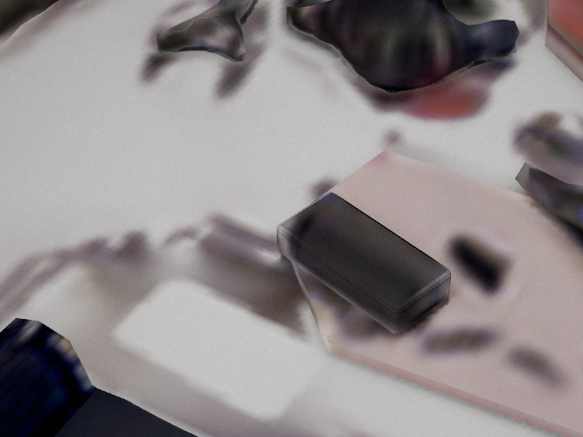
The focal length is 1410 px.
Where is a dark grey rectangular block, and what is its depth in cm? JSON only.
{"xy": [377, 282], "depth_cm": 91.6}
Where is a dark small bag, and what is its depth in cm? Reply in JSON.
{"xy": [394, 35], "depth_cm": 111.8}
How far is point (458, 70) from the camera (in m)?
1.14
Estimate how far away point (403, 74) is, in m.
1.12
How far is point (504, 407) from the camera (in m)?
0.88
